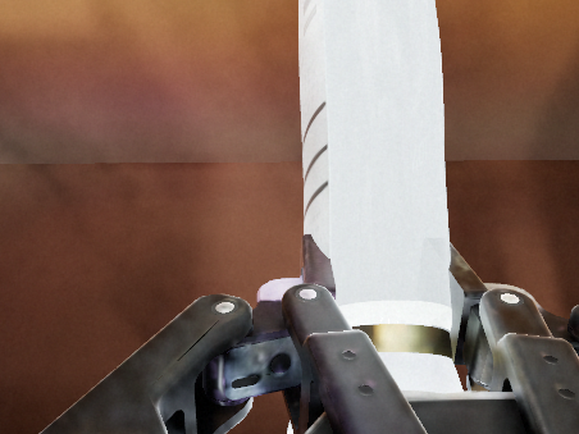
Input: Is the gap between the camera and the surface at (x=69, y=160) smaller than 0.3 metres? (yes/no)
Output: no
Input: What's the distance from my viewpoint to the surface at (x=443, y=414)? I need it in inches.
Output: Relative to the camera, the surface at (x=443, y=414) sits at a depth of 3.5 inches.
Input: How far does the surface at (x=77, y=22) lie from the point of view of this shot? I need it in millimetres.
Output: The camera is separated from the surface at (x=77, y=22) by 304 millimetres.
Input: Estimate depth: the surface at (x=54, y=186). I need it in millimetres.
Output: Measured from the camera, the surface at (x=54, y=186) is 454 millimetres away.
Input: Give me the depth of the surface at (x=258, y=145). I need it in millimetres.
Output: The surface at (x=258, y=145) has a depth from the camera of 427 millimetres.
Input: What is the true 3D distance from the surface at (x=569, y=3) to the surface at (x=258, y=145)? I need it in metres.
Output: Taking depth into account, the surface at (x=569, y=3) and the surface at (x=258, y=145) are 0.228 metres apart.
